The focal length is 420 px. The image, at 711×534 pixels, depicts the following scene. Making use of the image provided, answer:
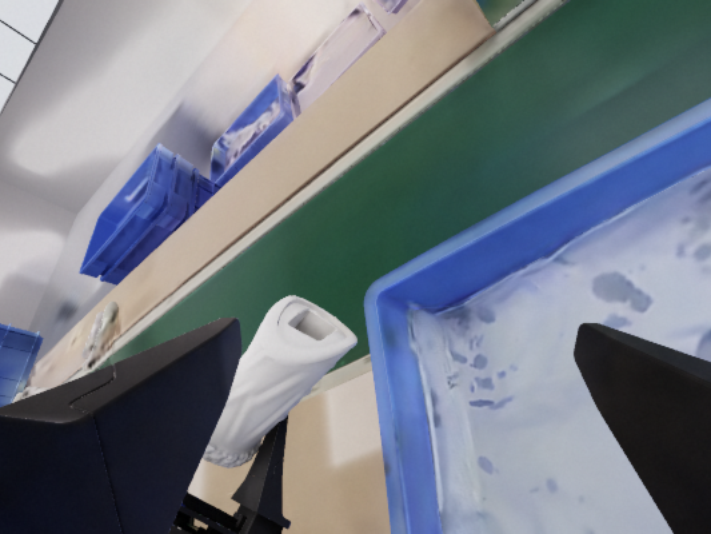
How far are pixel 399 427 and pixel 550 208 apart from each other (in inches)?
9.48

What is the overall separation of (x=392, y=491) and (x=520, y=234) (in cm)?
25.9

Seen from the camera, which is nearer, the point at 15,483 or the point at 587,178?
the point at 15,483

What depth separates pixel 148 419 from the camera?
71mm

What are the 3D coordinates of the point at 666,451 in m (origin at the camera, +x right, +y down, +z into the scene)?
(0.059, 0.035, 0.078)

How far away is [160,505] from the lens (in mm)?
75

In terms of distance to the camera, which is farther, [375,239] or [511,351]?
[375,239]

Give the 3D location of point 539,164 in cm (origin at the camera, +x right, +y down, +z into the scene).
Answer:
(23.2, -12.9, 52.6)

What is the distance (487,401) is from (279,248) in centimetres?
57.1

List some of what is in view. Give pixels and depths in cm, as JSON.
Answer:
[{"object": "blue tray", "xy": [587, 202], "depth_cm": 36.9}]

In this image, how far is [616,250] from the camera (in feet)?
1.279

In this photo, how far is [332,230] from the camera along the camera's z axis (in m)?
0.775

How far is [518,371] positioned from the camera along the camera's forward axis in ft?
1.347

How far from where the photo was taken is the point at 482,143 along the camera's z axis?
23.96 inches

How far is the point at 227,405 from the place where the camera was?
29.2 centimetres

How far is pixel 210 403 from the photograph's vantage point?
9.1 cm

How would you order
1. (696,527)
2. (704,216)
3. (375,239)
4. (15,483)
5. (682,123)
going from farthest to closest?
(375,239), (704,216), (682,123), (696,527), (15,483)

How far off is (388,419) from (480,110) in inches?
19.06
